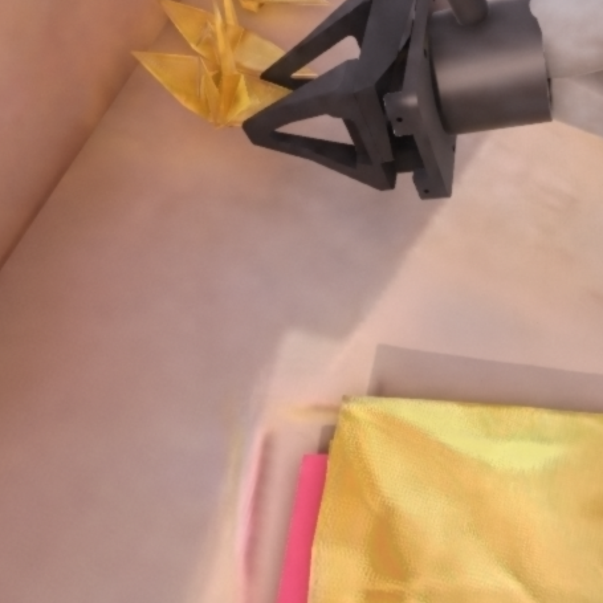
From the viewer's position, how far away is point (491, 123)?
0.250m

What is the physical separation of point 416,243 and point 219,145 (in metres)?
0.131

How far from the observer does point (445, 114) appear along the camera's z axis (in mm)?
249

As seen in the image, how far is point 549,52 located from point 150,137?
224 mm

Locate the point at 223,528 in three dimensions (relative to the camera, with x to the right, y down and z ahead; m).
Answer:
(-0.032, 0.090, 0.256)

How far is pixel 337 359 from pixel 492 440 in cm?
7.8

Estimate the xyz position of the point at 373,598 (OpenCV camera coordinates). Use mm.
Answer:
(27, 109, 238)

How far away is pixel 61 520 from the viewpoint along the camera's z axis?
25.2 centimetres

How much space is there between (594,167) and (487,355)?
16.2 centimetres

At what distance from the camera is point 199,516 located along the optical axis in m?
0.257

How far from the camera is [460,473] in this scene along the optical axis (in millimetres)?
260

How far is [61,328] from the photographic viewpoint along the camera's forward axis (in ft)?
0.940

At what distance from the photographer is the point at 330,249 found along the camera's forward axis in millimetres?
321

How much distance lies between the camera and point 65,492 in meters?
0.256

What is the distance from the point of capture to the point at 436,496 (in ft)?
0.836

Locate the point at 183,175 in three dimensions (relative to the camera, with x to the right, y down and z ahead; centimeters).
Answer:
(-6.7, -7.5, 33.3)

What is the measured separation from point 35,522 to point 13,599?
0.026 m

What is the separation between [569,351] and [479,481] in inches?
3.72
